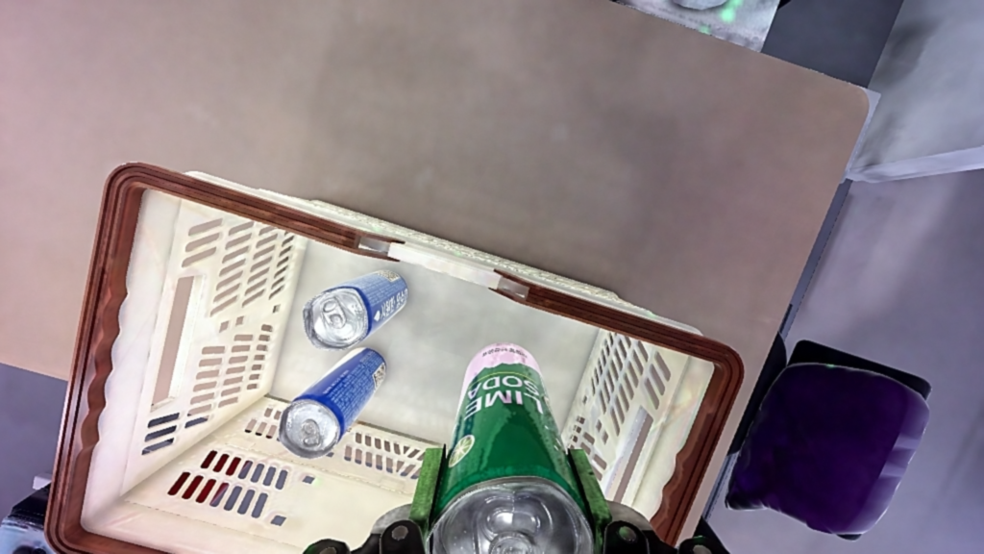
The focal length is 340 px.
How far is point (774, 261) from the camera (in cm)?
40.6
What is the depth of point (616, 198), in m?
0.396
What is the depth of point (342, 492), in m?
0.310
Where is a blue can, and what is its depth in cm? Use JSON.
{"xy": [307, 436], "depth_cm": 28.2}
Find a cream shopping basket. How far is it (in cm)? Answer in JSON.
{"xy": [128, 510], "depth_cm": 24.3}
